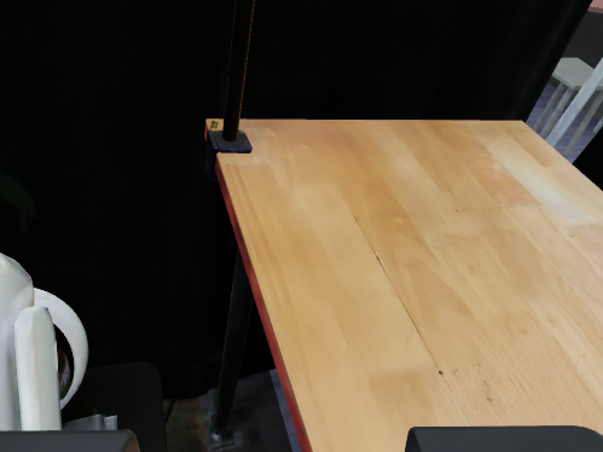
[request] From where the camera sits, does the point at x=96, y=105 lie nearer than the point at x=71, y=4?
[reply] no
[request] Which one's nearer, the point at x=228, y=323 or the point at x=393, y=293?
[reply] the point at x=393, y=293
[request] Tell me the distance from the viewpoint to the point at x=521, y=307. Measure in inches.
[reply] 20.8 inches
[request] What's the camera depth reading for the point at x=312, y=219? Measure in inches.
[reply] 22.4 inches
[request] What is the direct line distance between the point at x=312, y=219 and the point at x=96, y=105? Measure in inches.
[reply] 13.5 inches
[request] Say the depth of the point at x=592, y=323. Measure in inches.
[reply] 21.0 inches
